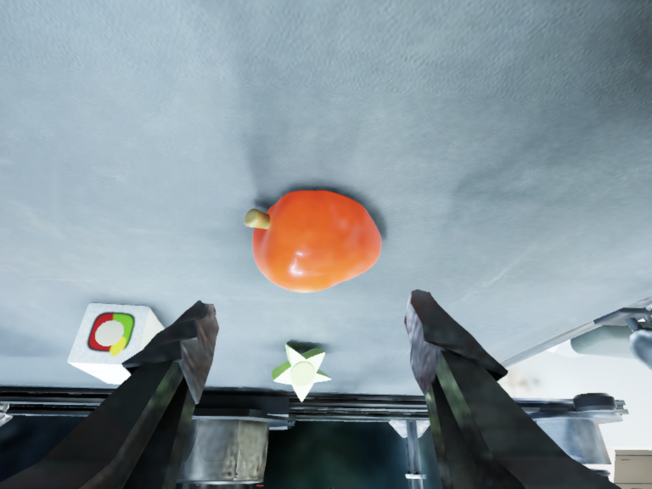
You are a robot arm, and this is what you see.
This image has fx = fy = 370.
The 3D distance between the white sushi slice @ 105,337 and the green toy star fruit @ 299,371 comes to 14.1cm.
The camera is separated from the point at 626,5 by 8.0cm.
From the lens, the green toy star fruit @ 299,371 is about 29.7cm away.
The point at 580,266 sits 18.7cm from the camera.
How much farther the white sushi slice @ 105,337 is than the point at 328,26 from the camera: 13.9cm.
